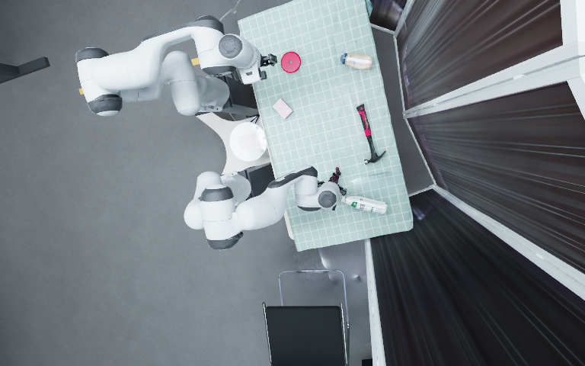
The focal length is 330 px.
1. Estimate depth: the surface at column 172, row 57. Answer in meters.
1.28 metres
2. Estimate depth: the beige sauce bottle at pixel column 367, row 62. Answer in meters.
1.48 metres
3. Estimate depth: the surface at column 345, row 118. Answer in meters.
1.58 metres
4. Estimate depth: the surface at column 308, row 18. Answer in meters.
1.54 metres
